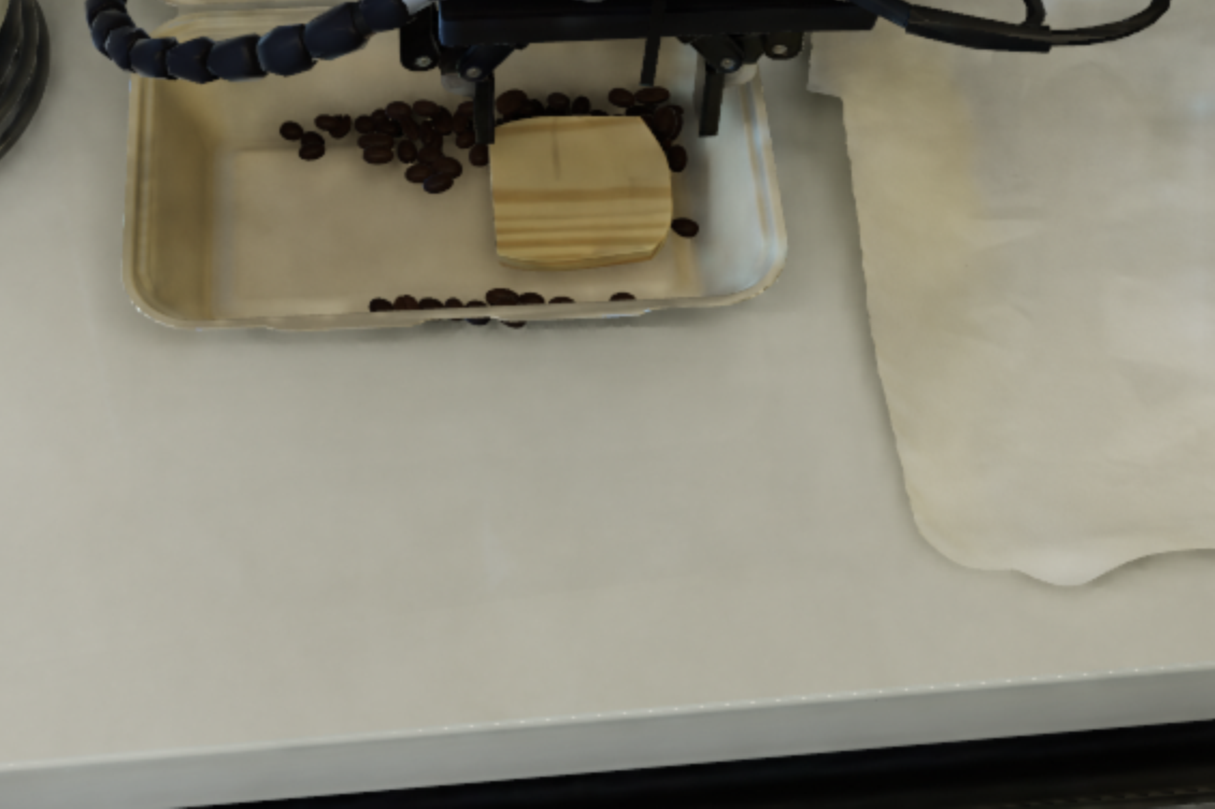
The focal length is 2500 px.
Quick one: is the wooden block at [601, 205] under 4 cm wide? Reply YES or NO.
NO.
Estimate the camera's range to the wooden block at [601, 205].
Roughly 93.6 cm from the viewpoint.
